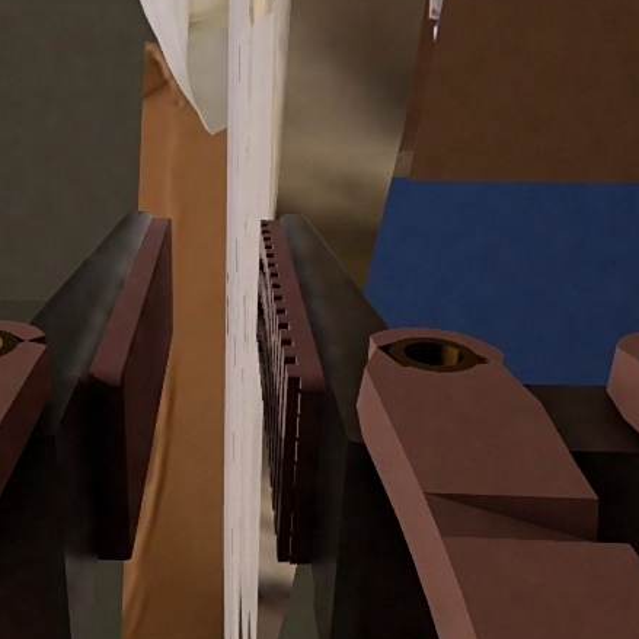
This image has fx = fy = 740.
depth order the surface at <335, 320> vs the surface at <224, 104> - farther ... surface at <224, 104>
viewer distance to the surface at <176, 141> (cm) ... 52
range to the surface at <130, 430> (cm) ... 6
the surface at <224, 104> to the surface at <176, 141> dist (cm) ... 17
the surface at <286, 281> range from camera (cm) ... 8
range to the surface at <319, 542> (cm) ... 6
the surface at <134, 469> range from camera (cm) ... 7
